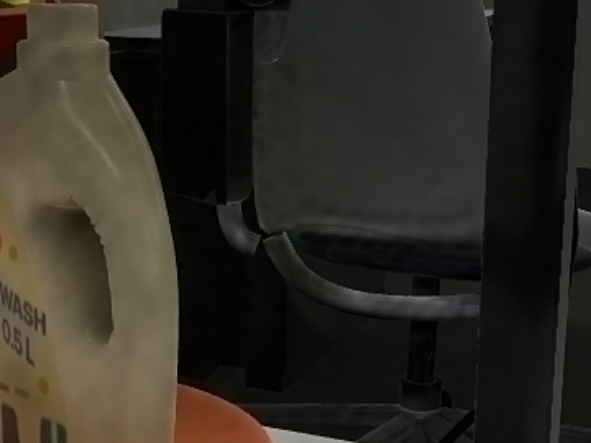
Q: What's the depth to the surface at (209, 197)?
A: About 25.1 centimeters
Q: For the surface at (409, 430) and the surface at (537, 120), which is farther from the camera?
A: The surface at (409, 430)
Q: Tell me if the surface at (407, 137) is beyond 300 centimeters from the camera. (Y/N)
A: N
Q: Tell which is farther away: the surface at (58, 51) or the surface at (332, 40).
A: The surface at (332, 40)
Q: distance the surface at (409, 430) and the surface at (537, 120)
A: About 153.4 centimeters
Q: Compute the depth of the surface at (279, 438) in camera coordinates.
A: About 41.4 centimeters
